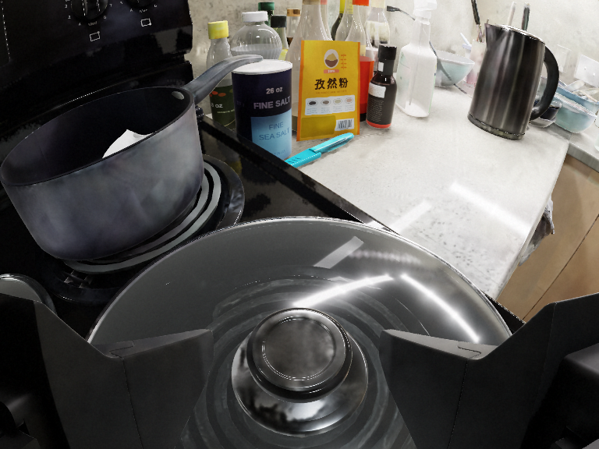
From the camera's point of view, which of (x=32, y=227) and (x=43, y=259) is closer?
(x=32, y=227)

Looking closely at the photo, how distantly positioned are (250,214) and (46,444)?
0.252 m

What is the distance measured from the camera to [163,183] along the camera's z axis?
213 mm

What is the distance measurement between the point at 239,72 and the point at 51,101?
28.1 centimetres

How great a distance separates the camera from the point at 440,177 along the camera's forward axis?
42.0cm

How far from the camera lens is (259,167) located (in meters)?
0.339

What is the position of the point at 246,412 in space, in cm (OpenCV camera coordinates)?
(-2.2, 7.8, 11.1)

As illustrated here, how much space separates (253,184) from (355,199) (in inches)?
5.17

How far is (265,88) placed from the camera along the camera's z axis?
36.7 centimetres

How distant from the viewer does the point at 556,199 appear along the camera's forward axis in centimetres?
72.1

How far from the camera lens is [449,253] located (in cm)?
30.4

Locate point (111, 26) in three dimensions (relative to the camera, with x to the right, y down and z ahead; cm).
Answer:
(-24.6, -25.9, 29.1)

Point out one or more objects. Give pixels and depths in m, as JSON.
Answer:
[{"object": "spray bottle", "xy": [409, 70], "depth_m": 0.553}, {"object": "dark grey saucepan", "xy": [104, 197], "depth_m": 0.180}, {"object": "electric kettle", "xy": [515, 72], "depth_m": 0.465}, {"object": "small dark sauce bottle", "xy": [387, 97], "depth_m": 0.499}, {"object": "yellow spice bag", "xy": [323, 78], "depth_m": 0.443}]

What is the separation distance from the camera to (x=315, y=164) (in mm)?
439

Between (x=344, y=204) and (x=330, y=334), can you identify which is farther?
(x=344, y=204)

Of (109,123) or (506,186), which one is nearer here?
(109,123)

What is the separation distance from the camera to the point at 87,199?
173mm

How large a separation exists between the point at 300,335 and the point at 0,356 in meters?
0.100
